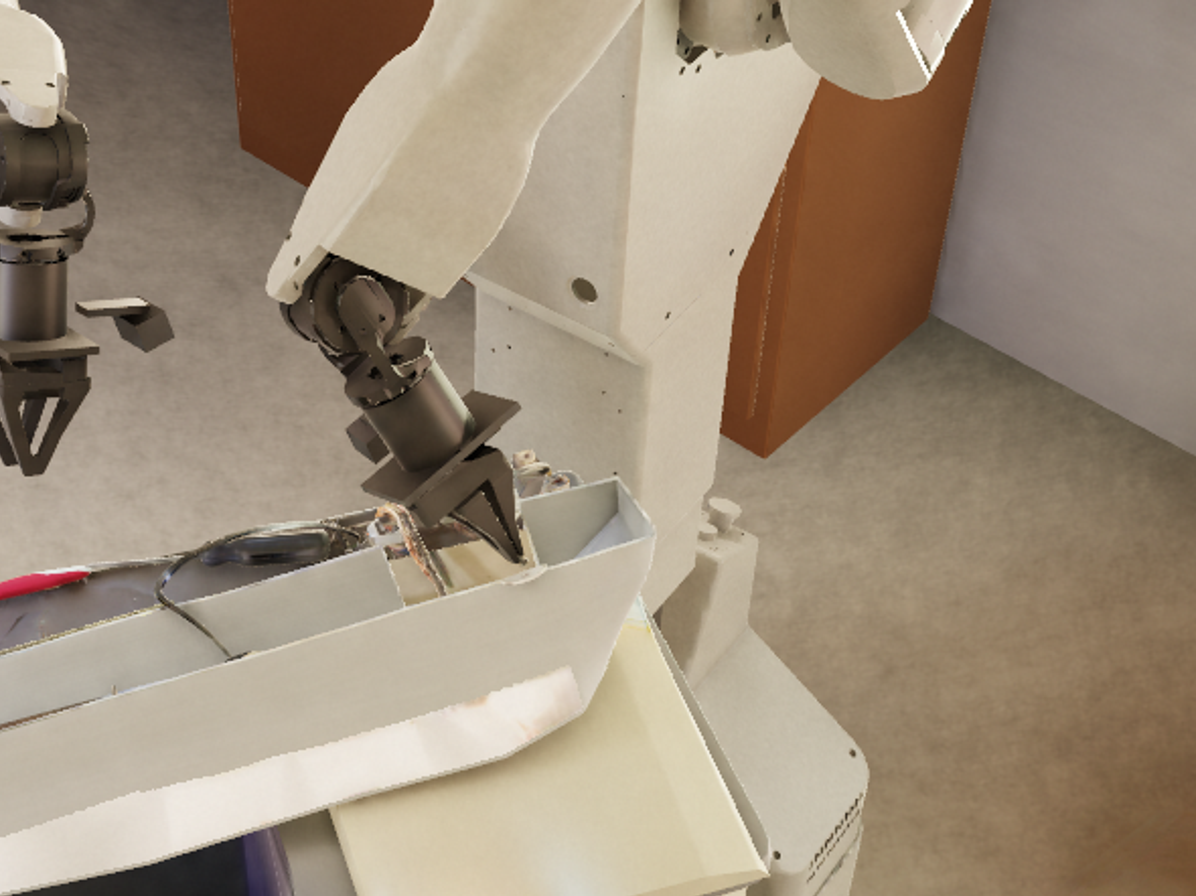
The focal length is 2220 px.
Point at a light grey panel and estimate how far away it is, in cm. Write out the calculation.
Pixel: (335, 698)
Edges: (194, 600), (261, 829)
Size in the image = sqrt((261 - 194)^2 + (829 - 600)^2) = 239 px
True size ≈ 16.7 cm
Depth = focal length * true size / size in the image = 2220 * 16.7 / 239 = 155.1 cm
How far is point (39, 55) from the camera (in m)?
1.531
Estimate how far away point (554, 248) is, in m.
1.781
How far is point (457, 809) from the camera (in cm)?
149.9
